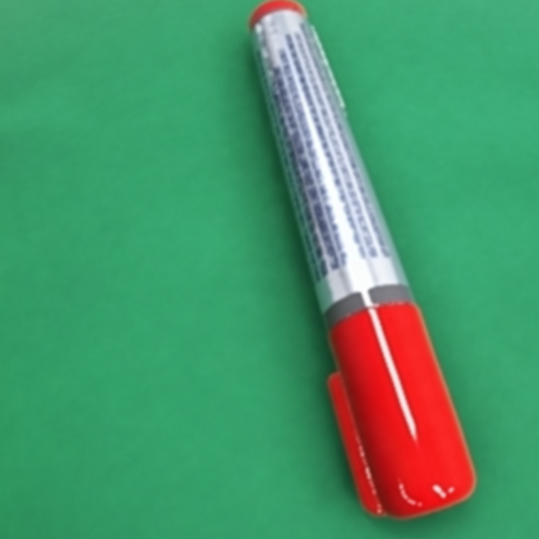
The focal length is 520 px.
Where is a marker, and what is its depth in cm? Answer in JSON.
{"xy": [320, 190], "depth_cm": 10.1}
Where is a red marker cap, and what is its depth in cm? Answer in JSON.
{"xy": [406, 440], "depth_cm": 7.6}
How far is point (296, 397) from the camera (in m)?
0.096
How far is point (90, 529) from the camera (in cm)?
7.9
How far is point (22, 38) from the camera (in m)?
0.154
